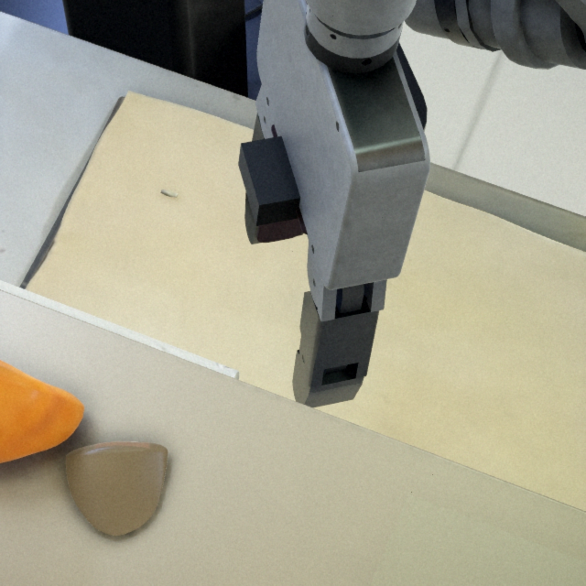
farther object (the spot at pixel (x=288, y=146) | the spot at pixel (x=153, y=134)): spot at pixel (x=153, y=134)
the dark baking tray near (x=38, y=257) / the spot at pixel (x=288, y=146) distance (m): 0.4
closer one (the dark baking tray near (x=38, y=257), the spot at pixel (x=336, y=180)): spot at pixel (x=336, y=180)
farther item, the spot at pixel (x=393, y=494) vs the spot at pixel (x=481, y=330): spot at pixel (x=481, y=330)
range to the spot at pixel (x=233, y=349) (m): 1.3
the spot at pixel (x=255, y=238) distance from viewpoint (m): 1.2
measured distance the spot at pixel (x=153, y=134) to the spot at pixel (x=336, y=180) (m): 0.5
